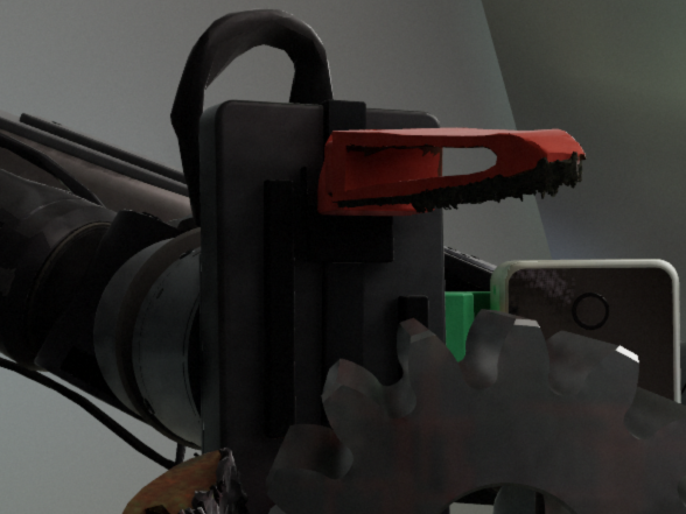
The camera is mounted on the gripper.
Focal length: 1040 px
Let me know the depth of the spot at pixel 560,366. Approximately 96 mm.
Determine the distance from the spot at pixel 517,182 to the spot at pixel 560,366. Approximately 57 mm.
Length of the straight line joining the spot at pixel 558,426 and the spot at pixel 403,241? Approximately 141 mm.
How far off is the spot at pixel 287,426 from whoever took this picture? Approximately 211 mm.
Say the depth of the spot at pixel 517,182. Approximately 149 mm.
What distance is the spot at pixel 588,350 from the camera at? Approximately 92 mm.
Out of the spot at pixel 77,195 and the spot at pixel 403,241, which is closer in? The spot at pixel 403,241.
